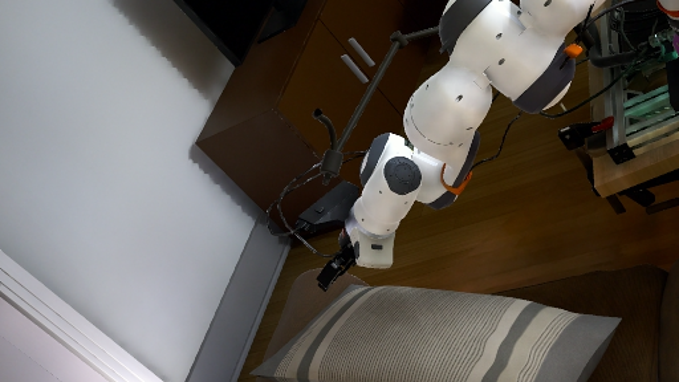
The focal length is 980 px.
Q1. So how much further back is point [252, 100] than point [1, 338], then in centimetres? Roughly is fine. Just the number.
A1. 62

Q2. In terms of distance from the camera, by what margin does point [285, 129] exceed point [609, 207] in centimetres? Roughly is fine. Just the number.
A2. 53

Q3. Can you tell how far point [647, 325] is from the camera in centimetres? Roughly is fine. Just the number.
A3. 184

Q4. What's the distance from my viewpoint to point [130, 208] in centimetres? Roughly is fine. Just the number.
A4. 337

